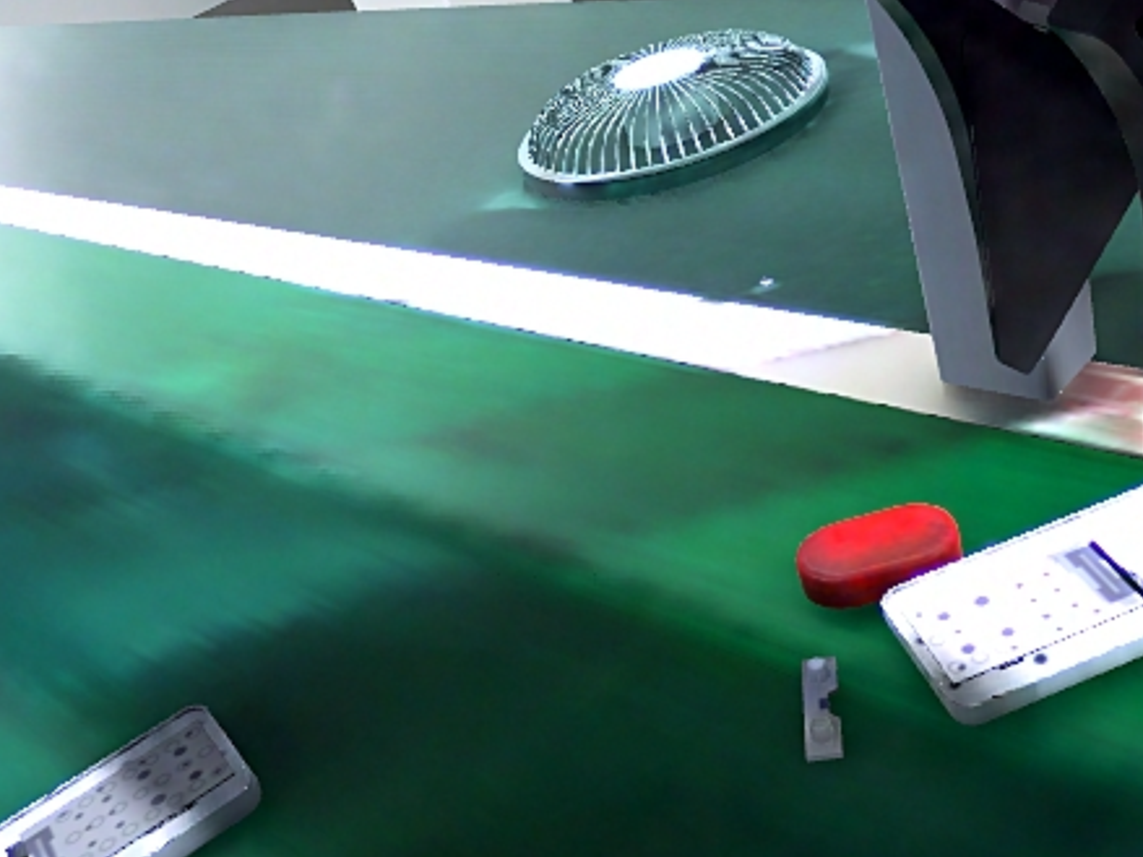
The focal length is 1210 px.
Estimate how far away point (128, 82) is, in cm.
138.3
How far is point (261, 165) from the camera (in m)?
0.994
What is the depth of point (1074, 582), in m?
0.372
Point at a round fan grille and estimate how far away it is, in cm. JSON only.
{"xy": [649, 102], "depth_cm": 75.2}
